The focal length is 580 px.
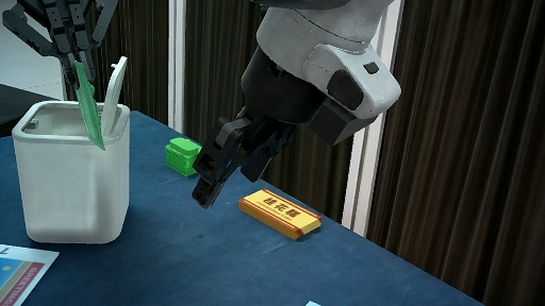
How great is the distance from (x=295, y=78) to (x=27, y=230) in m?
0.524

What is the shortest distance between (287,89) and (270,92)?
0.015 meters

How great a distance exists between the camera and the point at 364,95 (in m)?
0.453

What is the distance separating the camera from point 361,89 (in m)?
0.454

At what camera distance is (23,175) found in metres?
0.772

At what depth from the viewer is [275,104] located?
49.4 cm

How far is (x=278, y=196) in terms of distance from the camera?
96.8 centimetres

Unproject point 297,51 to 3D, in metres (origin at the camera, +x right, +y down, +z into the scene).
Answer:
(0.020, -0.080, 0.461)

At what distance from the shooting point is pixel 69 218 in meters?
0.801

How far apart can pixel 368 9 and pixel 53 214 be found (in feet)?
1.795

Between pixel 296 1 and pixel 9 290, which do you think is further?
pixel 9 290

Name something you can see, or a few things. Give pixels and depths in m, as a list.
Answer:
- white bin (80,172): 0.772 m
- green packet (83,92): 0.637 m

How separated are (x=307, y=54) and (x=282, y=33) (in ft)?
0.086

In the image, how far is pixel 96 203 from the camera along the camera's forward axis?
794 millimetres

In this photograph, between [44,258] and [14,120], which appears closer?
[44,258]

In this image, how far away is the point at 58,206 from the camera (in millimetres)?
792

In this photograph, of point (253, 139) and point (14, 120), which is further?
point (14, 120)

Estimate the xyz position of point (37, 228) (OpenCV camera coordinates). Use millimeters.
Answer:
(-324, 105, 805)
